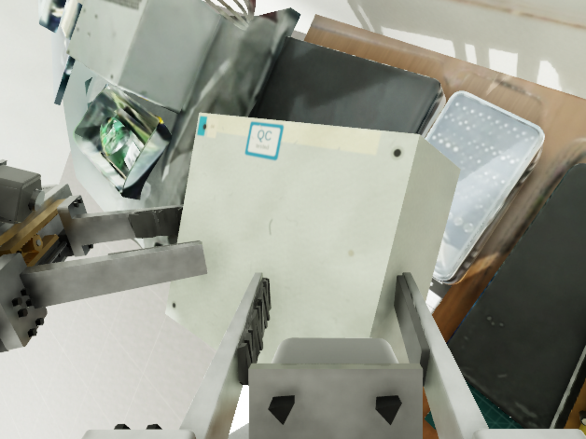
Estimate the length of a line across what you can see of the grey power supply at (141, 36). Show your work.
Physical size ≈ 16.5 cm
Edge pixels: (81, 10), (201, 62)
Size in pixels = √((201 - 81)² + (62 - 10)²) = 131 px
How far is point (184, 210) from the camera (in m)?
0.22
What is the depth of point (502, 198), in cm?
29.1
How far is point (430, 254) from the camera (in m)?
0.20
